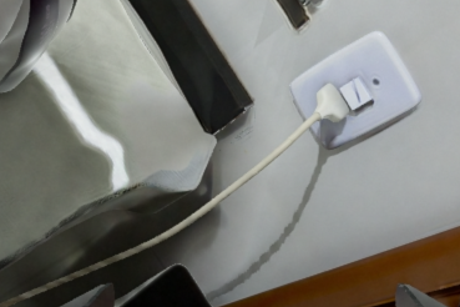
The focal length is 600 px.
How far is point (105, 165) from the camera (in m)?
0.578
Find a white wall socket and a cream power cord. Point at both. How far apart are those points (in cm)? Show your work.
White wall socket: pixel (397, 94), depth ≈ 53.3 cm
Cream power cord: pixel (333, 100), depth ≈ 55.3 cm
Offset in the image plane ≈ 5.5 cm
Depth offset = 55.3 - 53.3 = 2.0 cm
Distance = √(offset in the image plane² + depth offset²) = √(5.5² + 2.0²) = 5.9 cm
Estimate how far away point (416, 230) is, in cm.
59.2
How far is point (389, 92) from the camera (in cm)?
53.6
